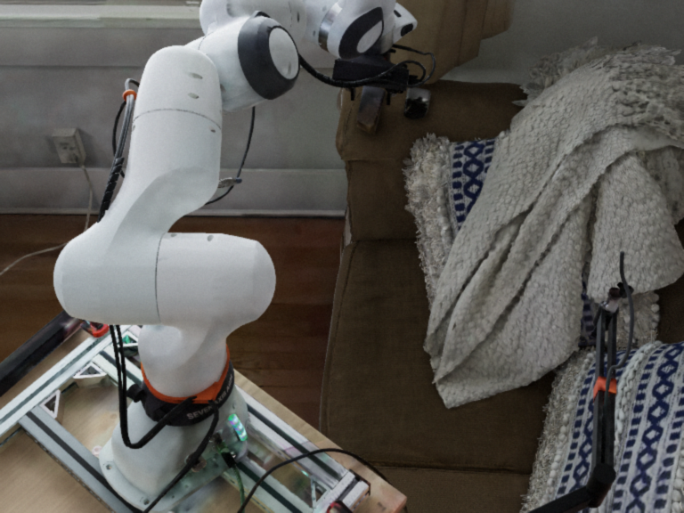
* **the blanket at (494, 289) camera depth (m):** 1.60
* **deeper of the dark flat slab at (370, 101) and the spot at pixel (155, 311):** dark flat slab at (370, 101)
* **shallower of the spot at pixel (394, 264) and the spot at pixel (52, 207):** spot at pixel (394, 264)
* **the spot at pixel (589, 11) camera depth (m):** 2.02
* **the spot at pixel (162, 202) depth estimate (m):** 1.00
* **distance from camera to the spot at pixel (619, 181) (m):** 1.47
